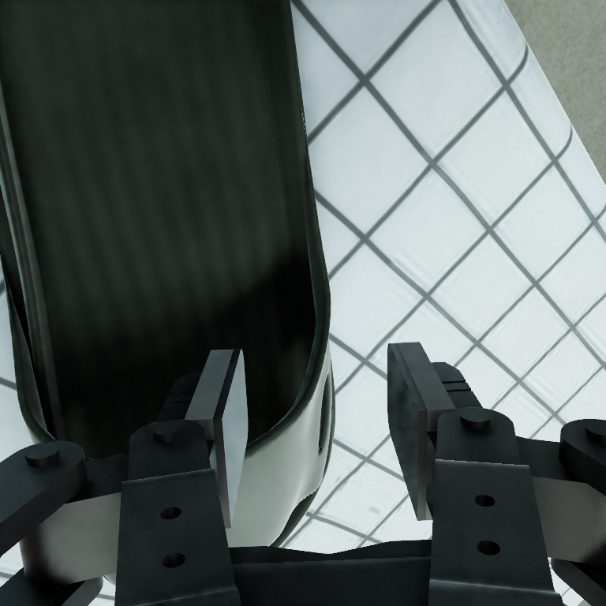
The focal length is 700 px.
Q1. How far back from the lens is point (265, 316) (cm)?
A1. 25.0 cm

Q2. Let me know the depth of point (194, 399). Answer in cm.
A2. 12.8 cm

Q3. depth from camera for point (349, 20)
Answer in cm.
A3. 21.7 cm

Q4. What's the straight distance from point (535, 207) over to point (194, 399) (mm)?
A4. 214 mm

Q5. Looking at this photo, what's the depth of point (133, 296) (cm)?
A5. 22.2 cm

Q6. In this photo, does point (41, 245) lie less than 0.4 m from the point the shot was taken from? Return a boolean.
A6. true

